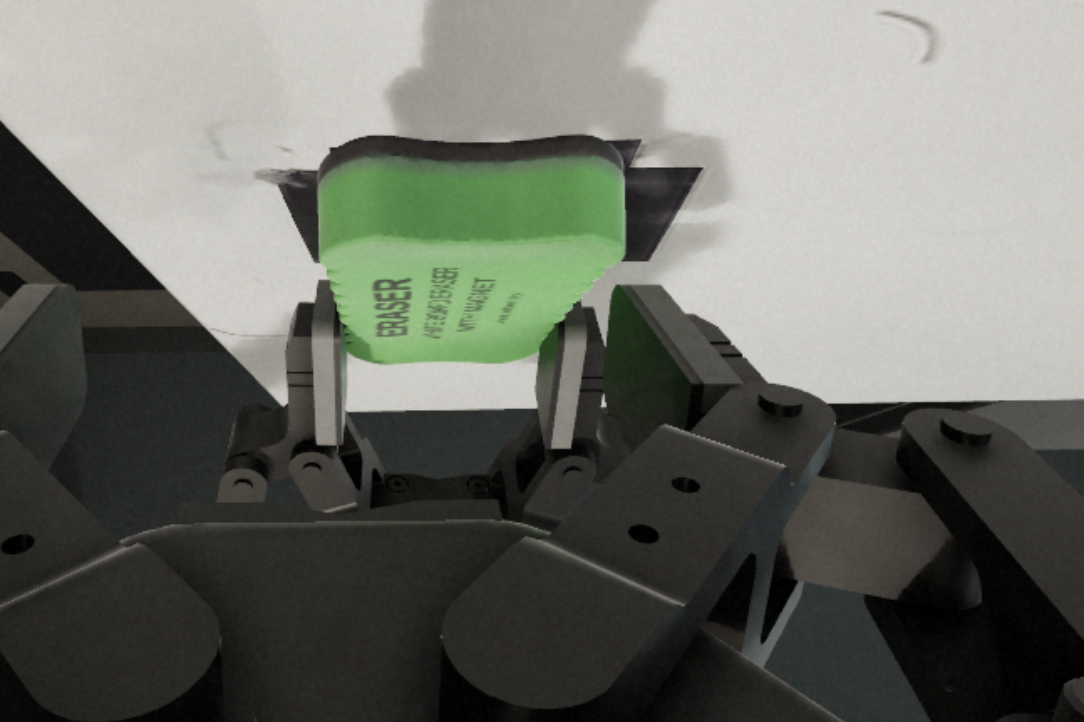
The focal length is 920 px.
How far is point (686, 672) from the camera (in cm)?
6.9
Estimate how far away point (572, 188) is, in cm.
14.4
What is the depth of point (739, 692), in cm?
6.7
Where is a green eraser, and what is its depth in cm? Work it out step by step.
Pixel: (516, 263)
Edge pixels: (318, 250), (624, 248)
Size in pixels = sqrt((624 - 318)^2 + (250 - 248)^2) = 306 px
True size ≈ 5.0 cm
Distance from the camera = focal length * true size / size in pixels = 920 * 5.0 / 306 = 15.0 cm
